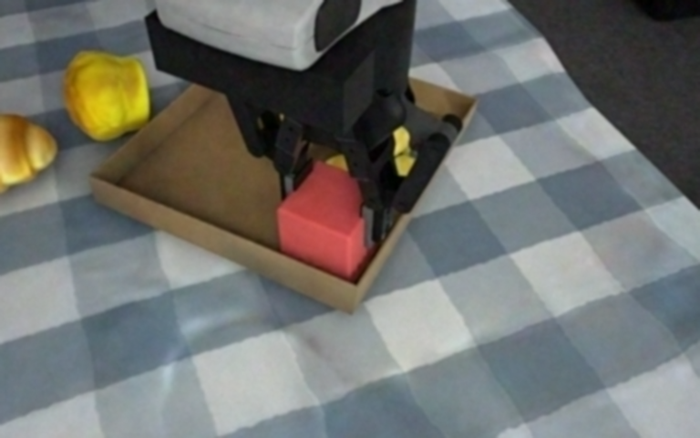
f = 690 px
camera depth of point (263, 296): 42.9 centimetres
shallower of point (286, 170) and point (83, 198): Point (286, 170)
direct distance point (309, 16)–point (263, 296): 23.1 centimetres
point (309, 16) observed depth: 23.4 centimetres
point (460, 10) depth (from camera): 65.8 centimetres
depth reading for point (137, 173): 49.7 centimetres
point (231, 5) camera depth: 23.8 centimetres
